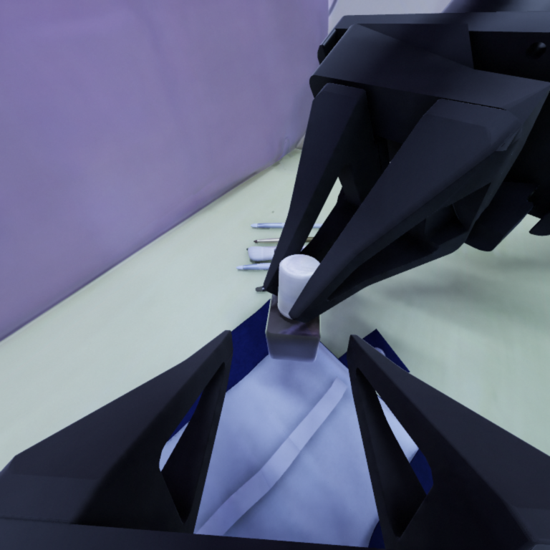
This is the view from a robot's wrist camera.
the spot at (270,367) behind the spot at (334,60) (depth): 4.7 inches.
the spot at (392,31) depth estimate: 2.9 inches.
the spot at (431,74) depth from viewpoint: 2.6 inches.
the spot at (289,450) depth: 6.0 inches.
true distance the spot at (511,61) to the spot at (270,367): 8.2 inches.
depth of the spot at (403,200): 2.5 inches.
